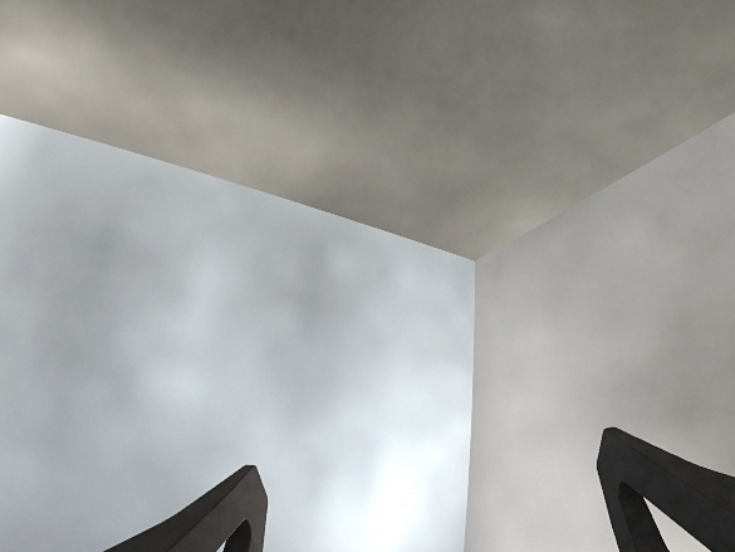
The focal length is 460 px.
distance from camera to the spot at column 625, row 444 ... 9 cm
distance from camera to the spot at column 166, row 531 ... 7 cm
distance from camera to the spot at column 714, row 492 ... 6 cm
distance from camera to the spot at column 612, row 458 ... 9 cm
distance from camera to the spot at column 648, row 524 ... 8 cm
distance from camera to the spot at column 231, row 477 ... 10 cm
